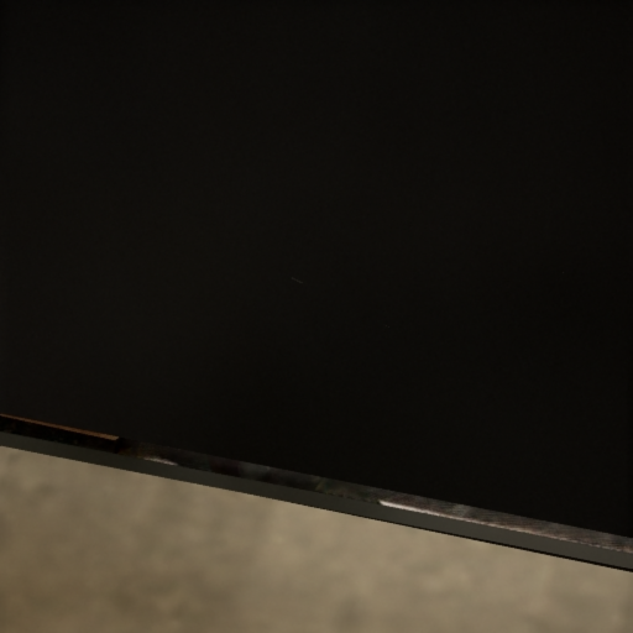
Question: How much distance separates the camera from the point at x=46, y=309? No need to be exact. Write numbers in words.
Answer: two hundred fifteen centimetres

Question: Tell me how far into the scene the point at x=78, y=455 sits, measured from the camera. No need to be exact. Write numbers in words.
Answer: two hundred forty-six centimetres

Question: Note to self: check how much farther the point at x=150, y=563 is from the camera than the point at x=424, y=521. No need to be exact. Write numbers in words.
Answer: one hundred ten centimetres

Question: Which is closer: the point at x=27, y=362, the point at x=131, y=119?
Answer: the point at x=131, y=119

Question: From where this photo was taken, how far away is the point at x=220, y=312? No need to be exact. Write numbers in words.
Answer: two hundred eight centimetres

